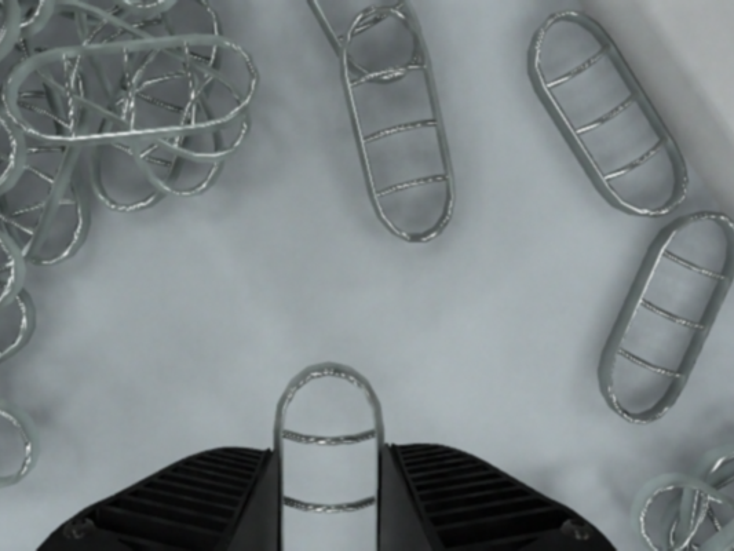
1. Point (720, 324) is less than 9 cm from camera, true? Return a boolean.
False
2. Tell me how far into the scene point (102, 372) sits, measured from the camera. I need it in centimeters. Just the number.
16.6
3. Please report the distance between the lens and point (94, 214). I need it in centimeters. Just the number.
16.3
